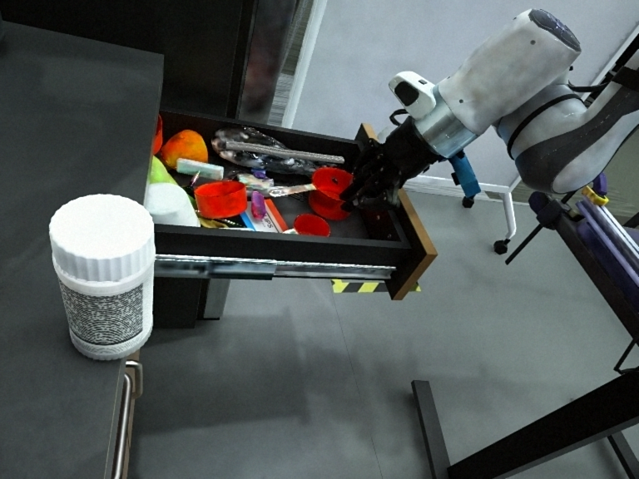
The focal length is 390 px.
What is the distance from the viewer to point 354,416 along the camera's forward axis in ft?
3.90

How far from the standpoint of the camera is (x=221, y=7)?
57.4cm

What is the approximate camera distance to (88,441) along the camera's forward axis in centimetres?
23.4

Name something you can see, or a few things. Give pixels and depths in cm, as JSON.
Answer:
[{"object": "white bottle", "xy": [104, 322], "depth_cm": 23.4}, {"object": "red cup", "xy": [324, 195], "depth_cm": 63.1}]

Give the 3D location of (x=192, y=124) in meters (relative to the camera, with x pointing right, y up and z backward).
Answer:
(-0.211, 0.192, -0.642)

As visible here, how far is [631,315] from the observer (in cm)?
56.4

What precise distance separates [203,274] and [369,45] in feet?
3.53

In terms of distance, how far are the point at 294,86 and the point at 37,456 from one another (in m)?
1.26

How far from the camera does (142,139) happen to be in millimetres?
448

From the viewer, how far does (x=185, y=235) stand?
0.46 m

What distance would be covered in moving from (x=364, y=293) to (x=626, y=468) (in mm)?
1044

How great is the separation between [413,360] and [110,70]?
1.27m

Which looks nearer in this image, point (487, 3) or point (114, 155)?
point (114, 155)

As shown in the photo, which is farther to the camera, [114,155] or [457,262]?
[457,262]

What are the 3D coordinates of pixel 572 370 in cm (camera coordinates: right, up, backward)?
(106.0, -54.8, -161.4)

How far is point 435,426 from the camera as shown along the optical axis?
3.868 ft

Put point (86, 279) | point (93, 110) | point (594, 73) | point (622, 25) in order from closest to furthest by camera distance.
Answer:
1. point (86, 279)
2. point (93, 110)
3. point (622, 25)
4. point (594, 73)

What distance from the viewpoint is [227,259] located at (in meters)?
0.50
